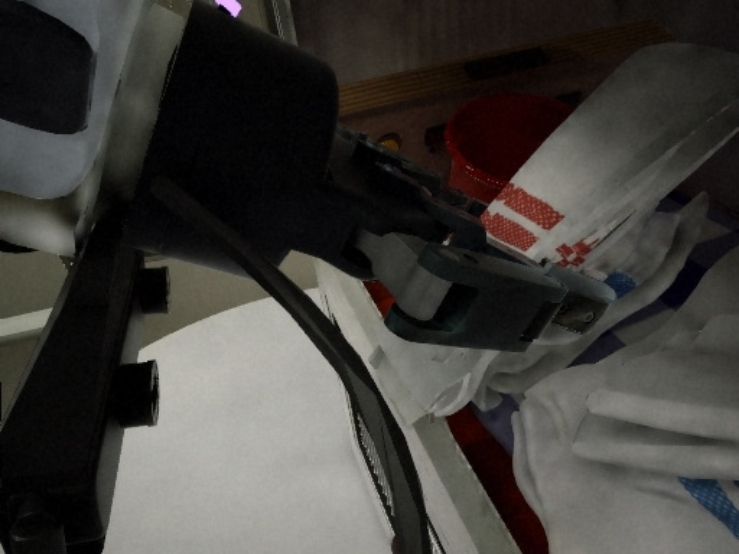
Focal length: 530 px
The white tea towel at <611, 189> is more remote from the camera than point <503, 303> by 4.1 cm.
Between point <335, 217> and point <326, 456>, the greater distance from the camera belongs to point <326, 456>.
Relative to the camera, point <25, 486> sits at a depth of 11.9 cm.
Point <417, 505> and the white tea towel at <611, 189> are 14.6 cm apart.
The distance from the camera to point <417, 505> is 8.5 cm.
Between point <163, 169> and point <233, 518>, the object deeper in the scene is point <233, 518>.
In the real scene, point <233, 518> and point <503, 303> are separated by 52.3 cm, point to point.
